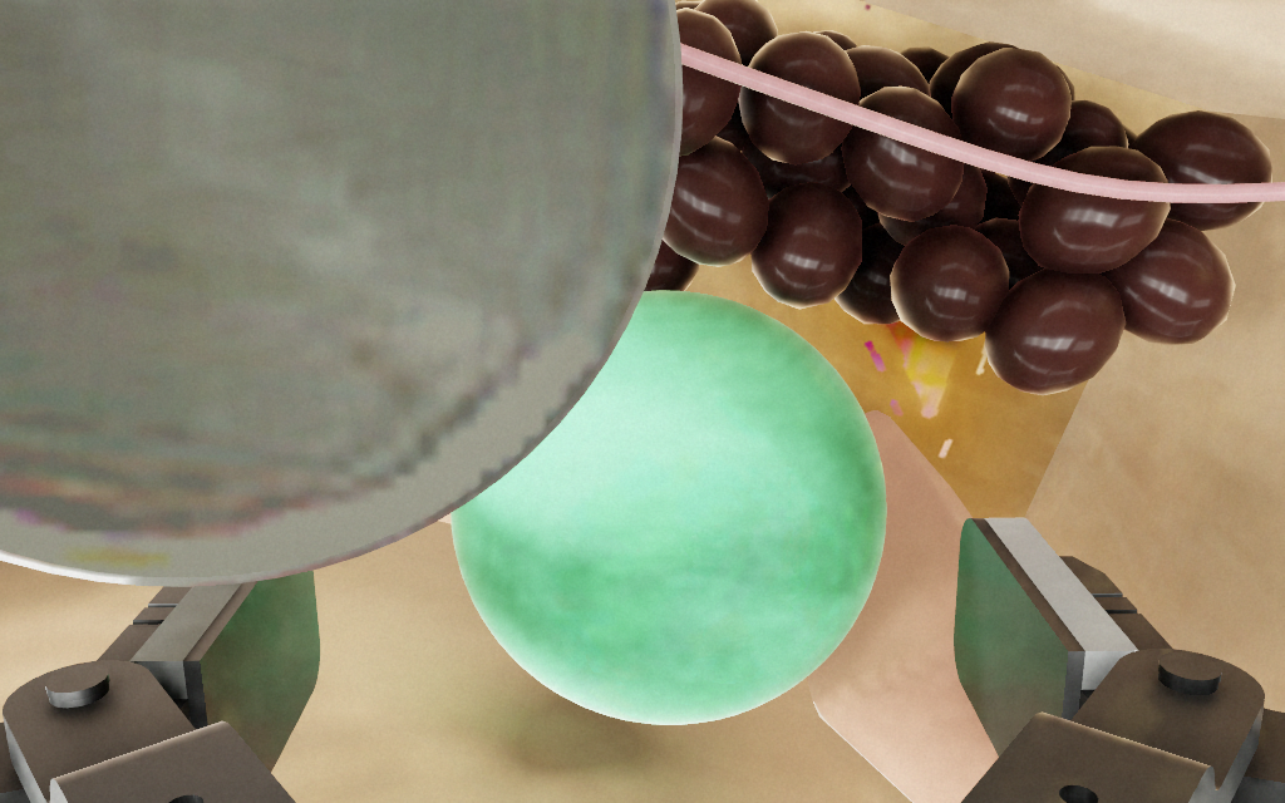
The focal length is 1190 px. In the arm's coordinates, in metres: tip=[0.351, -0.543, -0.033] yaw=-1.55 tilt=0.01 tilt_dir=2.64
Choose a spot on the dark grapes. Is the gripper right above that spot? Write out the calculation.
Dark grapes: pixel (1003, 260)
Spot straight below the gripper: (638, 436)
Offset right in the picture ≈ 0.056 m
Offset up in the picture ≈ 0.034 m
Picture right, in the arm's axes = (cos(yaw), sin(yaw)) = (cos(-1.55), sin(-1.55)) = (0.021, -1.000)
Picture up, in the arm's axes = (-sin(yaw), cos(yaw)) = (1.000, 0.021)
Move = offset right * picture right + offset up * picture up = 0.056 * (0.021, -1.000) + 0.034 * (1.000, 0.021) = (0.035, -0.055) m
Goal = tip + move = (0.351, -0.543) + (0.035, -0.055) = (0.386, -0.598) m
Distance to move = sqrt(0.035^2 + (-0.055)^2) = 0.065 m
Lined up (within 0.02 m)? 0.065 >= 0.02, so no
